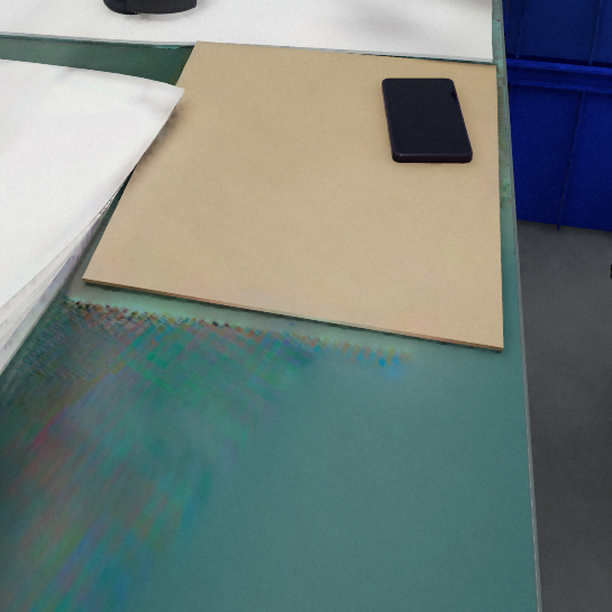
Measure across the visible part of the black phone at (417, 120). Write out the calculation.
Actual size ≈ 7.9 cm
Opposite edges: (386, 120), (463, 120)
Size in pixels = 463 - 386 = 77 px
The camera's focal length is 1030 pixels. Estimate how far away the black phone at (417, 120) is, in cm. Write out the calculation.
Depth = focal length × actual size / size in pixels = 1030 × 7.9 / 77 = 105.7 cm
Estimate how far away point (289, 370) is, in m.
0.785
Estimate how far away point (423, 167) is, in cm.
101.1
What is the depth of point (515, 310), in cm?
83.7
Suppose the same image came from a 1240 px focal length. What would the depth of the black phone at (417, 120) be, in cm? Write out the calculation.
Depth = focal length × actual size / size in pixels = 1240 × 7.9 / 77 = 127.2 cm
